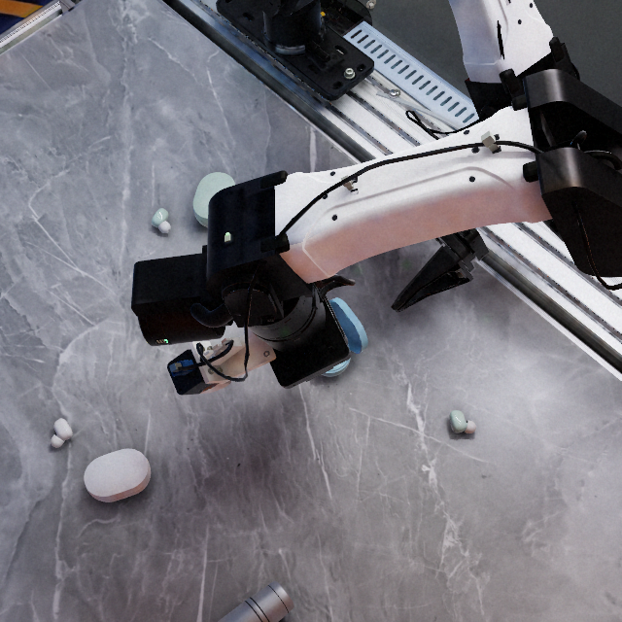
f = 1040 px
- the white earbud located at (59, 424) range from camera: 98 centimeters
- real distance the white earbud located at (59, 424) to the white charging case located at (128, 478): 9 centimeters
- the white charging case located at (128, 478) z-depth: 94 centimeters
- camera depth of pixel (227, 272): 70 centimeters
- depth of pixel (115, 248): 109 centimeters
